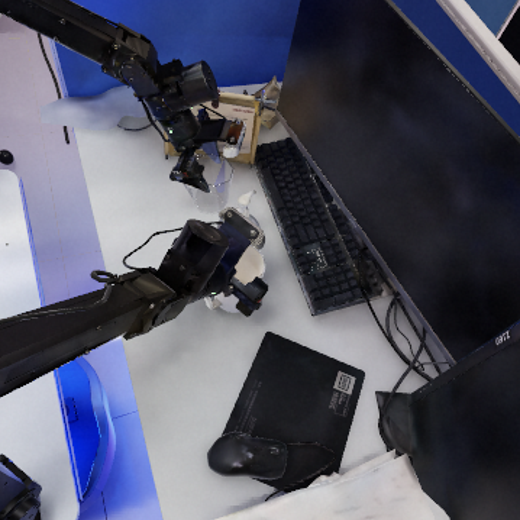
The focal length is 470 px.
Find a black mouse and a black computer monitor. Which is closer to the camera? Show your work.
Black mouse: at (245, 458), depth: about 71.5 cm
Black computer monitor: at (509, 212), depth: about 57.5 cm
Compare the depths: 57.5 < 71.5
Answer: black computer monitor
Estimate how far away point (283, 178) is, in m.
1.032
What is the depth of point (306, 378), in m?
0.843
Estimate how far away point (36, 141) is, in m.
1.857
